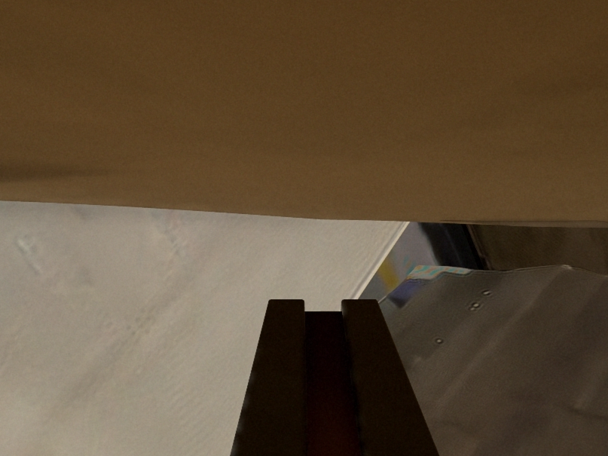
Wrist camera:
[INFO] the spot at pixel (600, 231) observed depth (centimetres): 136
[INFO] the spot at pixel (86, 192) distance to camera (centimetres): 15
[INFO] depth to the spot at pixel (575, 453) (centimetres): 85
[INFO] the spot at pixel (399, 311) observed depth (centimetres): 139
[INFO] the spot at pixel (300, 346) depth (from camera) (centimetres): 7
